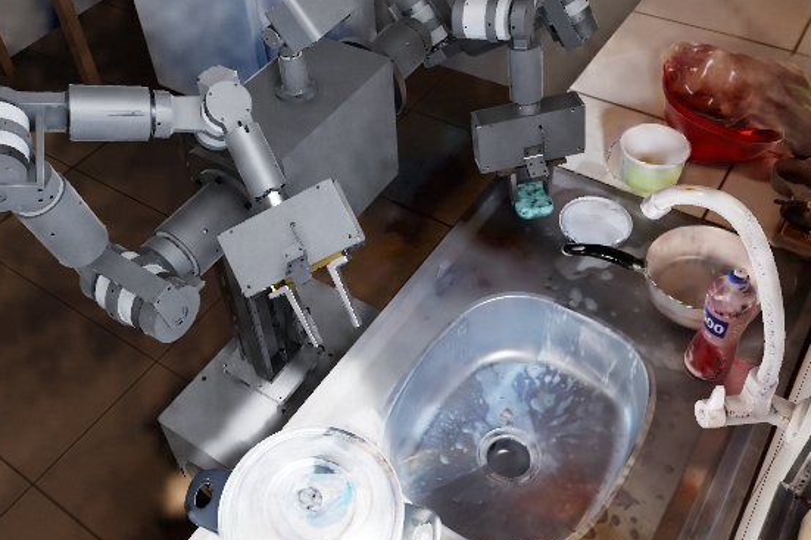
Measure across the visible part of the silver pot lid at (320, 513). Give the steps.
Actual span ~ 22.4 cm
Endpoints: (222, 513), (403, 513)
Span in the image = 403 - 222 = 181 px
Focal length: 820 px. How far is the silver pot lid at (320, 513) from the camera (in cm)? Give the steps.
Distance = focal length * actual span / span in the image = 820 * 22.4 / 181 = 101.5 cm
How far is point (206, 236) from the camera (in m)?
1.155
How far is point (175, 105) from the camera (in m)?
1.017
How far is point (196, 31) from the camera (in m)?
2.982
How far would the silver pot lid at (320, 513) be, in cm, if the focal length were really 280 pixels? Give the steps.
Distance = focal length * actual span / span in the image = 280 * 22.4 / 181 = 34.7 cm
